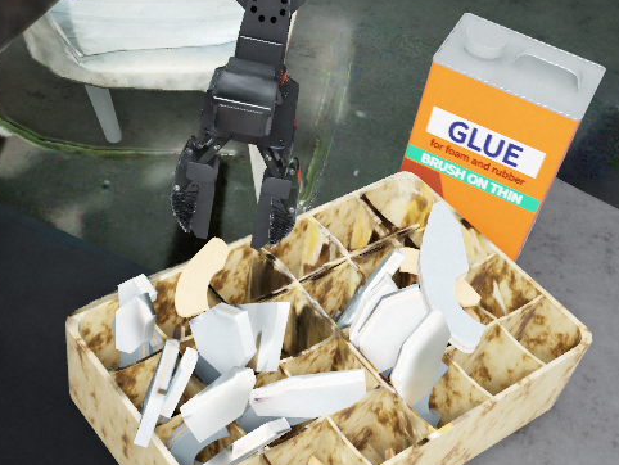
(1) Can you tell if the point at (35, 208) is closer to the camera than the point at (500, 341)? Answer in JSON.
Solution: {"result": false}
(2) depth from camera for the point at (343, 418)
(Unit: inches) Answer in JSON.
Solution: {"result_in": 36}
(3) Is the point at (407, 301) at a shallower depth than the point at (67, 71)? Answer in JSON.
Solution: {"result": true}
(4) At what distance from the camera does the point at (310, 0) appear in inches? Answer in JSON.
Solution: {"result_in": 86}
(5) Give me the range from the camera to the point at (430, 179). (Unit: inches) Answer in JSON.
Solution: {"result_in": 46}
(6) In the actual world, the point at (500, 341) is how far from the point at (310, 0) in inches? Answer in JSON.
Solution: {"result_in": 52}
